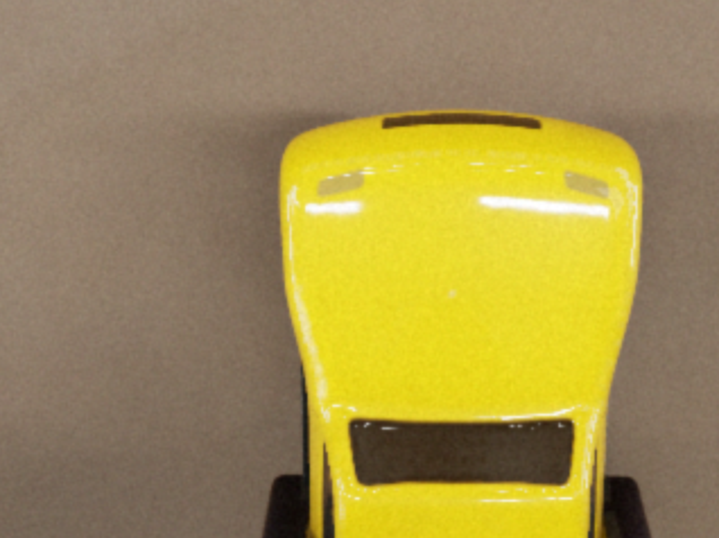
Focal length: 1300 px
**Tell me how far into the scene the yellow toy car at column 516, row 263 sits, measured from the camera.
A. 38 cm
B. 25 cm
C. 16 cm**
C. 16 cm

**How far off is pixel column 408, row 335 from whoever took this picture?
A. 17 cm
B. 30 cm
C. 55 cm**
A. 17 cm

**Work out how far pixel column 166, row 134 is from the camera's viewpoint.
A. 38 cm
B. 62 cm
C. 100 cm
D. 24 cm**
D. 24 cm

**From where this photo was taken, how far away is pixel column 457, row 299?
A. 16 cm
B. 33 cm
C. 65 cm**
A. 16 cm

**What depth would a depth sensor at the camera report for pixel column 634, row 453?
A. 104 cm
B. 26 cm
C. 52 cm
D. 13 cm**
B. 26 cm

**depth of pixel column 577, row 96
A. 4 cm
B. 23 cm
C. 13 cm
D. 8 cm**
B. 23 cm

